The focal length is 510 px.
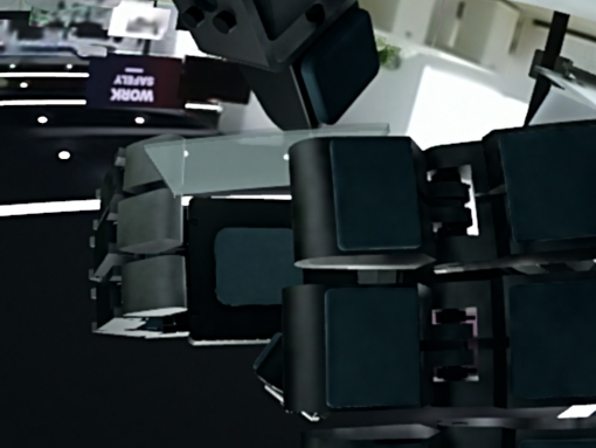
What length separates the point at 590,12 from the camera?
63.1 cm

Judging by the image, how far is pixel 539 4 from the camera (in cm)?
73.4

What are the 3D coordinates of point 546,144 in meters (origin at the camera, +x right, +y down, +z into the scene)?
(0.050, -0.017, 0.093)

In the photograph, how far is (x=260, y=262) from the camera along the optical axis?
34.4 cm

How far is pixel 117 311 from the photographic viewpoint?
0.23 metres

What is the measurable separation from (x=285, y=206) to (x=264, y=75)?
265mm

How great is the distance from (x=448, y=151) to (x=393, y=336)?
43 millimetres

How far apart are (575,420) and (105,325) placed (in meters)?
0.23

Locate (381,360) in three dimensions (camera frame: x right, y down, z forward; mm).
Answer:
(16, 25, 91)

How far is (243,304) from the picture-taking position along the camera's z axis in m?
0.33

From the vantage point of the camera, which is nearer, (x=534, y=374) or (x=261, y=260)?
(x=534, y=374)

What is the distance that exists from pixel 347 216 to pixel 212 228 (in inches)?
10.28

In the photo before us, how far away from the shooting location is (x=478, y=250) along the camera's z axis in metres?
0.10

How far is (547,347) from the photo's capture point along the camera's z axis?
8.7cm

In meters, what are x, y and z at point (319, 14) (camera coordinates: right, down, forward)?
(0.005, -0.040, 0.093)

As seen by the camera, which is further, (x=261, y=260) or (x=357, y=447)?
(x=261, y=260)

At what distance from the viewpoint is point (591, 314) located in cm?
8.5

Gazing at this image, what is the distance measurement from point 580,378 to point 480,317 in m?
0.03

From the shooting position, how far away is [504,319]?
0.309 ft

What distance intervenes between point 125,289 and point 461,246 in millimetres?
172
